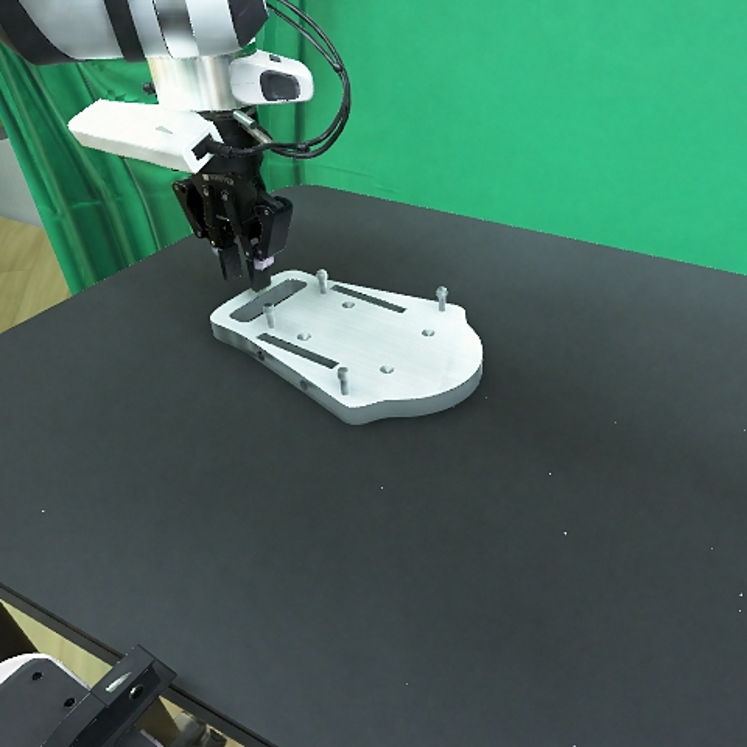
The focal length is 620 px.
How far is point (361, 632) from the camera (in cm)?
38.7
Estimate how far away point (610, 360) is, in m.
0.619
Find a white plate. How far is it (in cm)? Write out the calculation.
Location: (319, 338)
Edges: (213, 329), (482, 367)
Apparent span = √((482 - 213)² + (367 - 329)²) = 272 px
Real span ≈ 27.4 cm
Distance = focal length × real span / apparent span = 620 × 27.4 / 272 = 62.5 cm
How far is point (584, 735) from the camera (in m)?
0.342
